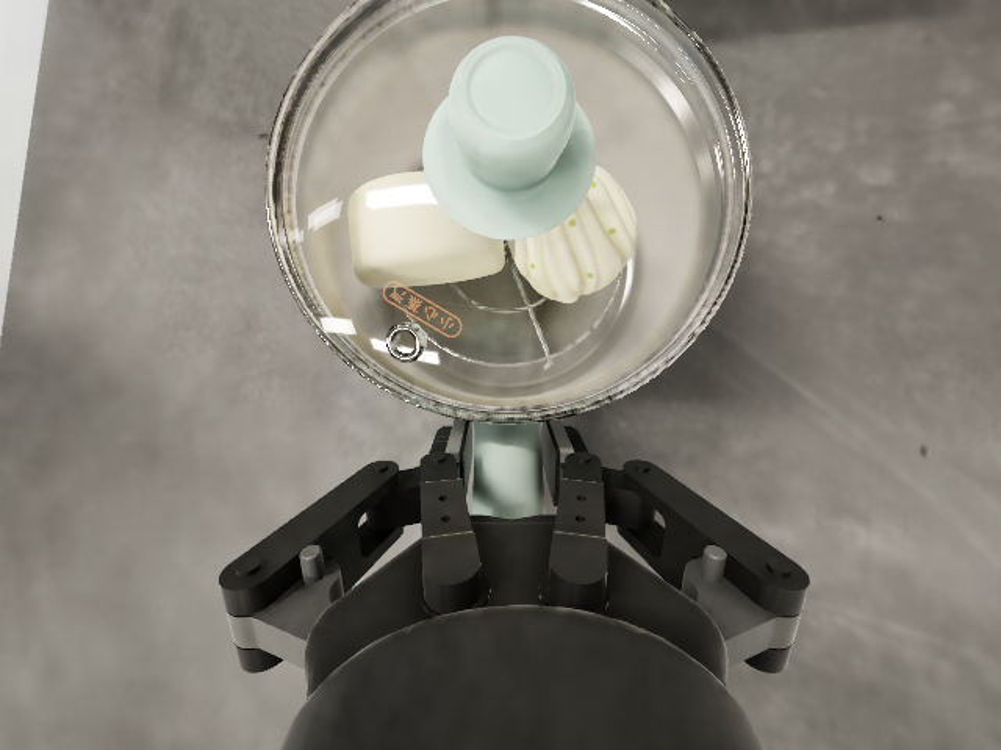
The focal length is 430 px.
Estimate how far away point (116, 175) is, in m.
0.24
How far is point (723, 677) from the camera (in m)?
0.08
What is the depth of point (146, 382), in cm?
23.4
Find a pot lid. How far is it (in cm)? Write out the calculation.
Location: (451, 267)
Edges: (265, 212), (750, 212)
Size in pixels = 750 - 265 = 485 px
True size ≈ 15.4 cm
Distance from the camera = focal length * true size / size in pixels = 430 * 15.4 / 485 = 13.7 cm
